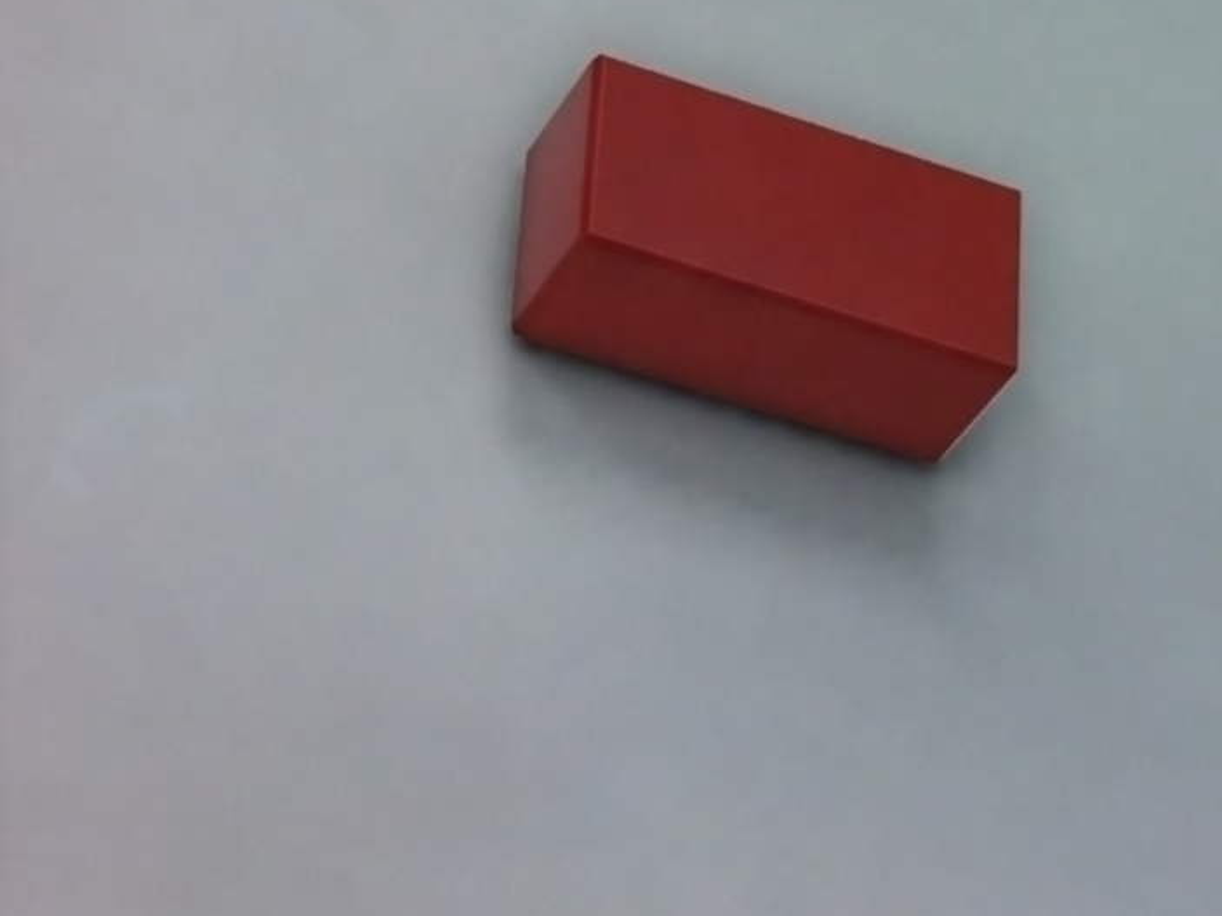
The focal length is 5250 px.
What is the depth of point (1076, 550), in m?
0.449
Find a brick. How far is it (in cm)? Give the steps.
Position in the image: (847, 308)
Endpoints: (523, 184), (1020, 335)
Size in pixels = sqrt((1020 - 523)^2 + (335 - 184)^2) = 519 px
Actual size: about 4.3 cm
Distance = focal length * actual size / size in pixels = 5250 * 4.3 / 519 = 43.5 cm
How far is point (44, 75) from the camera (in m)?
0.427
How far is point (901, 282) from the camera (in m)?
0.434
